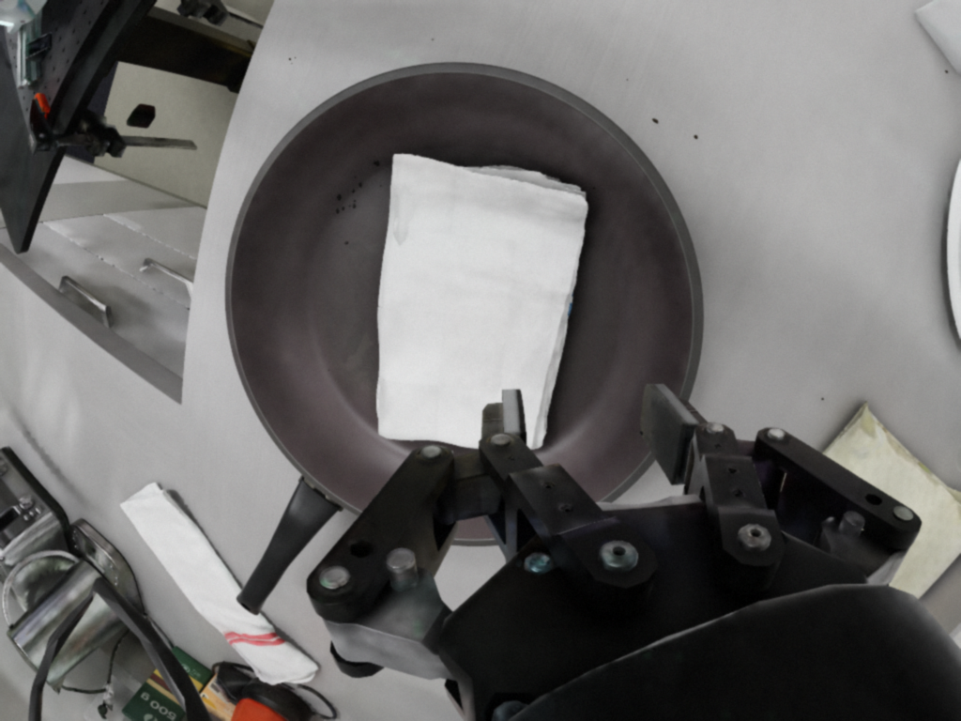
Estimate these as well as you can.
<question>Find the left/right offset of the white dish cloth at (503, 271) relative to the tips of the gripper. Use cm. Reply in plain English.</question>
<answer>2.6 cm left.</answer>
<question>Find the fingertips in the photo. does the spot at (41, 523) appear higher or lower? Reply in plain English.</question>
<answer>In the photo, the spot at (41, 523) appears lower than the fingertips.</answer>
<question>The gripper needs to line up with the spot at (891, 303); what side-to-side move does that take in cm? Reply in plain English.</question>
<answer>It comes to 27.2 cm right.</answer>
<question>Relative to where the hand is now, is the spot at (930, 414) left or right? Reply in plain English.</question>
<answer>From what I can see, right.</answer>
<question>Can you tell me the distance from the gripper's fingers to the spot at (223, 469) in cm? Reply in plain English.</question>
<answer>Looks like 40.9 cm.</answer>
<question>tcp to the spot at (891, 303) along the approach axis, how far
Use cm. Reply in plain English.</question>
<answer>I'd say 10.0 cm.</answer>
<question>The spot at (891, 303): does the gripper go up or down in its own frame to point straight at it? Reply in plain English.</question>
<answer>The gripper should go up.</answer>
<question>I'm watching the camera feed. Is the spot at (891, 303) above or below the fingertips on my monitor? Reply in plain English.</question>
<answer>In the photo, the spot at (891, 303) is above the fingertips.</answer>
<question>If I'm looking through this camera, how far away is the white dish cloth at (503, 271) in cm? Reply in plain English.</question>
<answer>28.0 cm or so.</answer>
